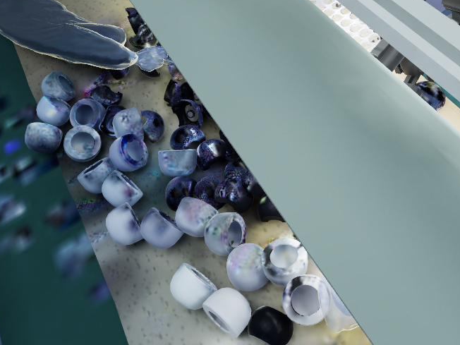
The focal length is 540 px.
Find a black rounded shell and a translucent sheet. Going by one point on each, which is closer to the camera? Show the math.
Black rounded shell: at (263, 320), depth ≈ 95.7 cm
Translucent sheet: at (90, 46), depth ≈ 139.0 cm
Comparison: 95.7 < 139.0
Closer to the camera: black rounded shell
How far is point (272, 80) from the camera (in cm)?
73.4
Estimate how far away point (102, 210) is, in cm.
124.5
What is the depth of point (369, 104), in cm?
66.9
